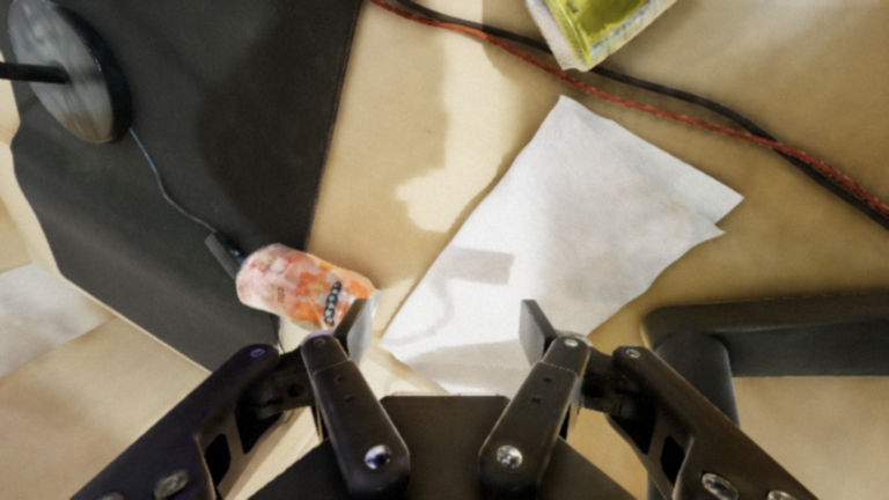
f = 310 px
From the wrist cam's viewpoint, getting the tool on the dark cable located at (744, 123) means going up.
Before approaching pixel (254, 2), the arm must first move 14.0 centimeters left and 18.6 centimeters up.
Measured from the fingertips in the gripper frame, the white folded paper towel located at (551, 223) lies 6.6 centimeters right, 3.7 centimeters up and 4.2 centimeters forward.
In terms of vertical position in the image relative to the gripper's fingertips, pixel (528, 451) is further down.
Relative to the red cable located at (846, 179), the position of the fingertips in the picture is lower.
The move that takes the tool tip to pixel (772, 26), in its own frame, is 16.2 centimeters right, 13.9 centimeters up and 3.0 centimeters forward.
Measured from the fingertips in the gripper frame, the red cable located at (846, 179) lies 20.8 centimeters right, 6.5 centimeters up and 1.6 centimeters forward.
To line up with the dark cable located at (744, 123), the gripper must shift right.
